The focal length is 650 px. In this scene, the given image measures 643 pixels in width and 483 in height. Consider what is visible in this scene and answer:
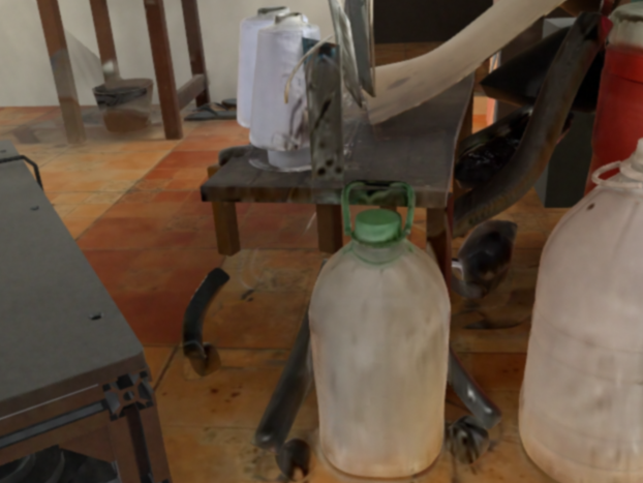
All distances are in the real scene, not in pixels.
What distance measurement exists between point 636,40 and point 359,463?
1.954 ft

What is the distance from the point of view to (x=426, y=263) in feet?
2.411

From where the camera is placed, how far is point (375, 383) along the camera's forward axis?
0.728 meters

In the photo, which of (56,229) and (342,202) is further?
(342,202)

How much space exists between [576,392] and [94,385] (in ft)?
1.756

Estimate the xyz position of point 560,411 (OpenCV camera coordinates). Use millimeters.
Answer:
(269, 190, 732)

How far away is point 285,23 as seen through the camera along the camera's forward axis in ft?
2.479

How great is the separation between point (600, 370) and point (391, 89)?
1.943 feet

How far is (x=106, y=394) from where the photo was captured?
0.397 m

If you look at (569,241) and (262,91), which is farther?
(262,91)

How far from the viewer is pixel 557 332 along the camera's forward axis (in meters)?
0.706

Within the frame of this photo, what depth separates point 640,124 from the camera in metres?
0.769

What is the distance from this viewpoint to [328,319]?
713 mm

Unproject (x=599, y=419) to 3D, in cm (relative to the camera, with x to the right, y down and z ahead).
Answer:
(30.1, 19.3, 70.7)

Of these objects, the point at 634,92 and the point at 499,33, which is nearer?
the point at 634,92

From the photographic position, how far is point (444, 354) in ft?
2.425

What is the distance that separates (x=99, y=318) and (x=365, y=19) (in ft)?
2.201
